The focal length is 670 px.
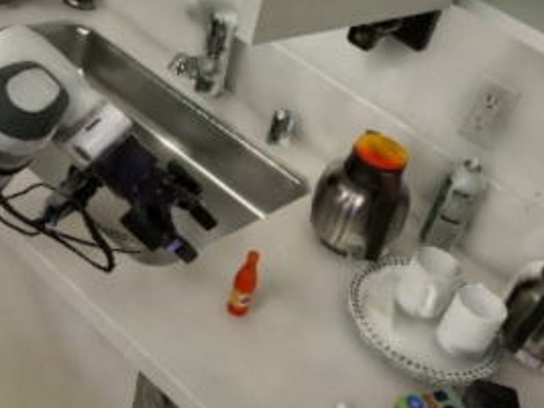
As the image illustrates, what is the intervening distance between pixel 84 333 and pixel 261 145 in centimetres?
52.5

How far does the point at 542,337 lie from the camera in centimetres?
98.3

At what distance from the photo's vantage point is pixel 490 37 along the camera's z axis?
109.4 cm

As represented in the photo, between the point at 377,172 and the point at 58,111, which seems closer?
the point at 58,111

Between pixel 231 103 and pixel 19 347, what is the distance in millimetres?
642

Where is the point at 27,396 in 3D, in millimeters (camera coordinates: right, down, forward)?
(-452, 358, 1260)

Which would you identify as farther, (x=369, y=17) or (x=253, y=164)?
(x=253, y=164)

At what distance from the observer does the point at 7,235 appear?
3.326ft

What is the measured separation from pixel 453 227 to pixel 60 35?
3.226 ft

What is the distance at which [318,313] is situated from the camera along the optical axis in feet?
3.32

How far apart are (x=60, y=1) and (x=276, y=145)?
671 millimetres

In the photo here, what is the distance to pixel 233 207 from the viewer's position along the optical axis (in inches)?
55.11

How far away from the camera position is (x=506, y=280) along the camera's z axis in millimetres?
1194

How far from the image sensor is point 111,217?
1.28 metres

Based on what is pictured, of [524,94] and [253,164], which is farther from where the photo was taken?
[253,164]

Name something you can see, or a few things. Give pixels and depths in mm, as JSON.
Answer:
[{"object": "small red sauce bottle", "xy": [247, 290], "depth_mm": 933}, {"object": "white mug", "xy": [479, 327], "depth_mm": 927}]

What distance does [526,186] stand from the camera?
1.13 meters

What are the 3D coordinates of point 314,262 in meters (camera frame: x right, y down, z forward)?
(0.072, 0.097, 1.105)
